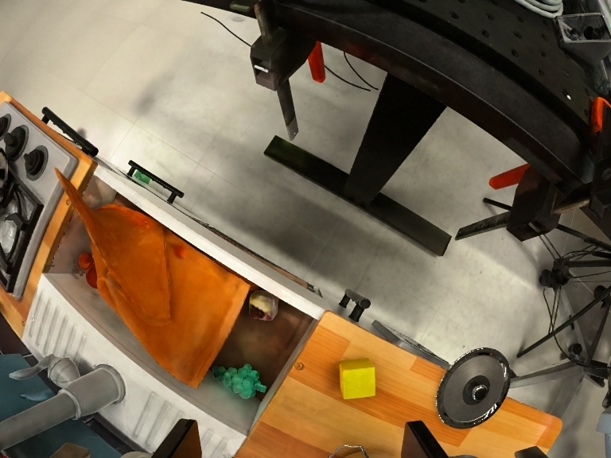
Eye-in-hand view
Compute the up-down displacement of the faucet spout located at (26, 424) from the gripper's pointing axis in the gripper frame.
=> 6.6 centimetres down in the wrist view.
Please report the distance between the lens and the yellow block located at (356, 371).
=> Approximately 24.1 centimetres.
Per the end effector's camera, does it need to go up or down to point at the orange cloth located at (160, 269)?
=> Up.
To center the gripper on the faucet located at (100, 391), go left or right?
=> My answer: left.
Would moving the gripper 30 centimetres in its pointing direction leave it still before the spot at (101, 289)?
=> no
Is the gripper's aim off the yellow block located at (356, 371) by no more than 2 centimetres?
=> no
How far do I shift left or right to line up with the faucet spout located at (26, 424)?
=> 22.0 centimetres to the left, more or less.
how far till the fingertips are even with the orange cloth located at (160, 269)
=> 18.7 centimetres in the pointing direction.
